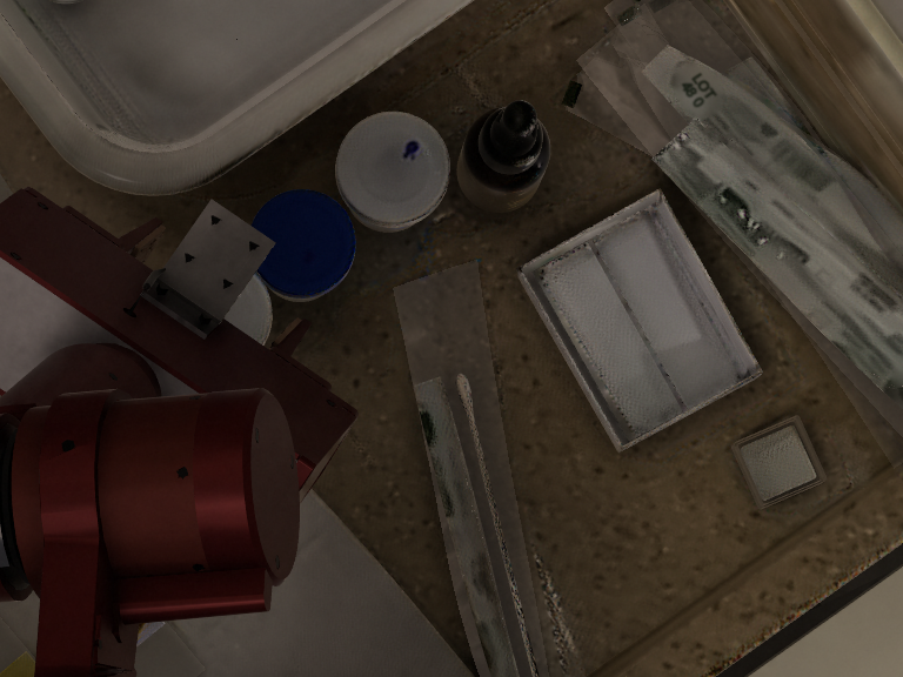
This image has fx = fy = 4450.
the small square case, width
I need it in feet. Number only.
0.1
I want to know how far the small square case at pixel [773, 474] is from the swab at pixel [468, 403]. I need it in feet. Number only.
0.4
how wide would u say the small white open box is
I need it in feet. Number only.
0.2
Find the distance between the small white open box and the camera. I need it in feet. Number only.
5.6
